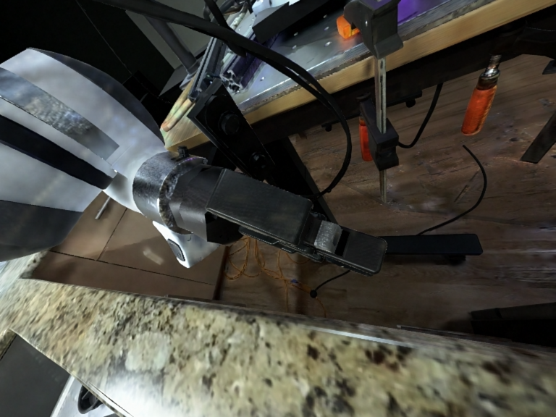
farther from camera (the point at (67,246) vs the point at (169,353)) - the point at (67,246)
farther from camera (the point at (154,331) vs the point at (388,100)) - the point at (388,100)
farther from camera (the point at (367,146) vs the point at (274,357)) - the point at (367,146)
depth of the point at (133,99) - 18.6 cm
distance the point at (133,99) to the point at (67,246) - 71.8 cm
